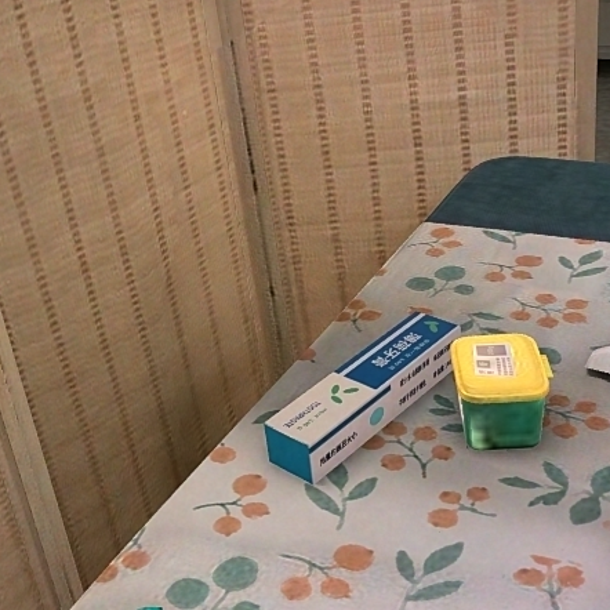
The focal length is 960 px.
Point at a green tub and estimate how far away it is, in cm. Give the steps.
Location: (504, 431)
Opposite edges: (462, 422), (542, 423)
Span in pixels = sqrt((542 - 462)^2 + (423 - 422)^2) = 80 px
Actual span: about 6.4 cm
Depth = focal length * actual span / span in pixels = 960 * 6.4 / 80 = 76.8 cm
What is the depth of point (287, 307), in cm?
154.7
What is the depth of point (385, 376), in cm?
84.3
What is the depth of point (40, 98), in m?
1.130
